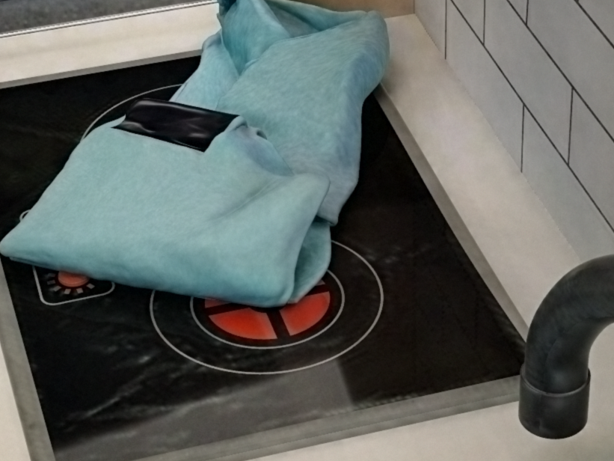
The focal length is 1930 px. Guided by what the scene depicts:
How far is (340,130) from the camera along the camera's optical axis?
2.716 ft

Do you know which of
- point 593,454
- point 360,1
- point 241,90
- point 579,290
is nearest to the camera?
point 579,290

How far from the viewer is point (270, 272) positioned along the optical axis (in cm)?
74.5

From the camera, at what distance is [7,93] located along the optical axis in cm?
89.2

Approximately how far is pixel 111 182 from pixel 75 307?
54 millimetres

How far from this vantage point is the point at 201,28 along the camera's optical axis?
942 mm

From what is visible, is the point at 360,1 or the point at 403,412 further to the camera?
the point at 360,1

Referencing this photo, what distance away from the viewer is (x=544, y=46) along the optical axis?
77.6cm

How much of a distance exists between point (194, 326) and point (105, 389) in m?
0.048

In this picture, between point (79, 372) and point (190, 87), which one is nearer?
point (79, 372)

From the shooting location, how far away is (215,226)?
0.752 meters

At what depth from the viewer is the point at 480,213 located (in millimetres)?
810

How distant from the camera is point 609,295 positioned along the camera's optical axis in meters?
0.557

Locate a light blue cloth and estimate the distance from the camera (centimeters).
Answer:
(176, 185), 76.9 centimeters

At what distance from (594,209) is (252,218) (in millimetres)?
134

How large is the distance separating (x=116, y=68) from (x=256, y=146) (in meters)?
0.145

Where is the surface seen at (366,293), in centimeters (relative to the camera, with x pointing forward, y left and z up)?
(76.2, -2.4, -2.5)

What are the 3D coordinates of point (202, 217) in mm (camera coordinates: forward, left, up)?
(756, 41, 5)
